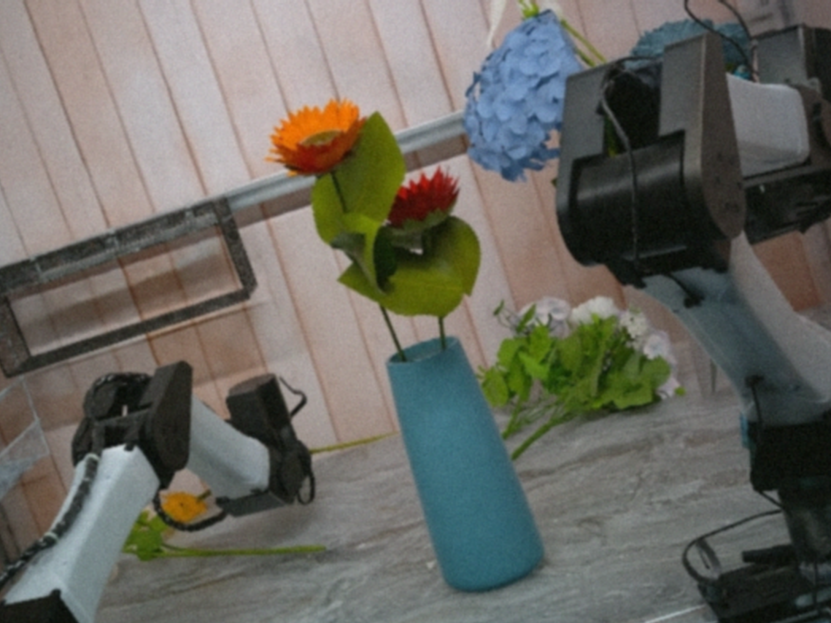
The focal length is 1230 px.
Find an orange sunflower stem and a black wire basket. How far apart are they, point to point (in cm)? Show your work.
Orange sunflower stem: pixel (345, 185), depth ≈ 100.8 cm
Black wire basket: pixel (247, 278), depth ≈ 156.3 cm
Gap in the image plane ≈ 13.1 cm
Depth gap = 156.3 − 100.8 = 55.5 cm
Straight-line distance = √(gap in the image plane² + depth gap²) = √(13.1² + 55.5²) = 57.0 cm
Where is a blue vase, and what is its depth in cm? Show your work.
Position in the image: (432, 394)
Edges: (420, 341), (502, 587)
Size in the image = √((502 − 420)² + (587 − 341)²) = 259 px
Real size ≈ 22.8 cm
Distance = focal length × real size / size in the image = 1230 × 22.8 / 259 = 108.3 cm
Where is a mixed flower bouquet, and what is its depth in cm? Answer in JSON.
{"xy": [652, 355], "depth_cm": 142.7}
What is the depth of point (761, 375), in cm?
80.5
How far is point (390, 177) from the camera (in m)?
0.98
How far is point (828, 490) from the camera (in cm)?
85.3
